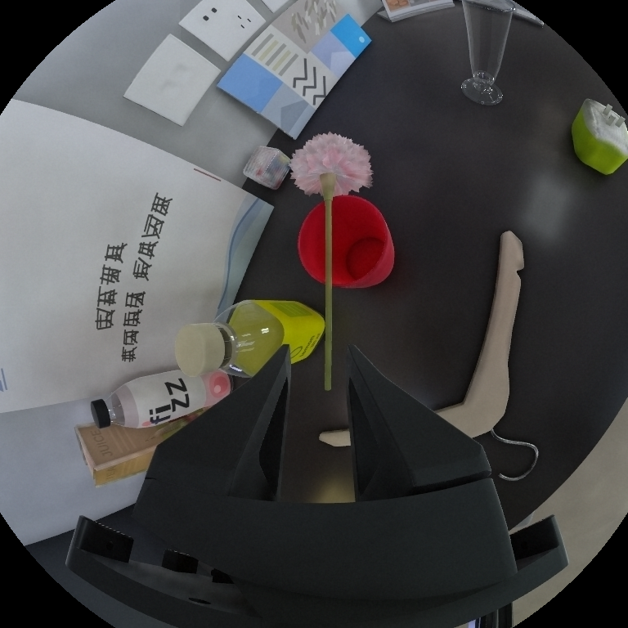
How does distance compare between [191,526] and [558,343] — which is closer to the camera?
[191,526]

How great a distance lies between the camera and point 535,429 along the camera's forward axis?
0.598 feet

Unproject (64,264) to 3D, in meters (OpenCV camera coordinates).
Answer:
(-0.212, -0.042, 0.141)

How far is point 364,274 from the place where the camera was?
26.2cm

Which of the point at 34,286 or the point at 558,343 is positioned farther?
the point at 558,343

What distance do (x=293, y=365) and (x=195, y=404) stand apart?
0.14 meters

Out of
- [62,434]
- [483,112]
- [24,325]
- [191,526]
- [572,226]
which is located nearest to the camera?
[191,526]

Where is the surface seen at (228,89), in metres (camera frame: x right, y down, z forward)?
(-0.102, -0.269, 0.211)

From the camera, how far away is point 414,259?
24.5 centimetres

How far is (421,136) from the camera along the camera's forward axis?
23.2cm

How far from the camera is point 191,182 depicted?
8.43 inches

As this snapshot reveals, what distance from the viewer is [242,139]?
28.9cm

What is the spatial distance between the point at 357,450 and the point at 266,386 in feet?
0.15

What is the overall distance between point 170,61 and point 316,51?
204 mm

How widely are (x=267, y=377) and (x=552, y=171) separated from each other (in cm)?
34.5

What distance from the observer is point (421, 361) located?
0.24 m

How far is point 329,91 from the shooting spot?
27.7cm
